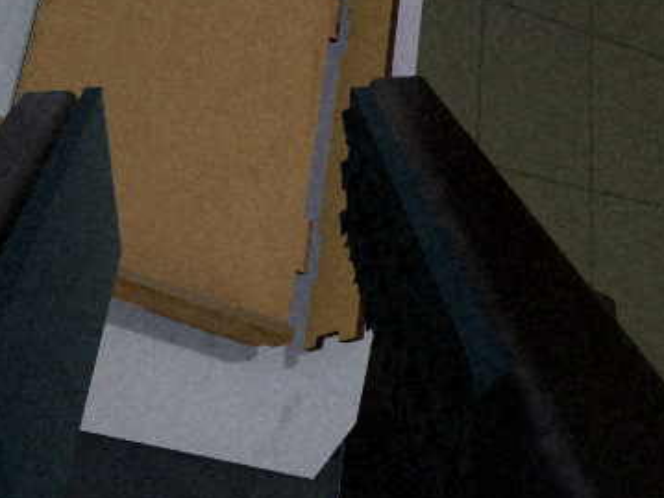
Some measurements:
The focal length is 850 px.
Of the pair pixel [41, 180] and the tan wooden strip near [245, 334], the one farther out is the tan wooden strip near [245, 334].
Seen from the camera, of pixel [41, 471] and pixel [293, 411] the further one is pixel [293, 411].
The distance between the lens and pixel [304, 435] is 23 cm.
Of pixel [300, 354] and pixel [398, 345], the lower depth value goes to pixel [398, 345].
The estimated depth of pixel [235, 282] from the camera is 22 cm.
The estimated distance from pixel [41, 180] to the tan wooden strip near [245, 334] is 15 cm.
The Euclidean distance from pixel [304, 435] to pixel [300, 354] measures 2 cm.
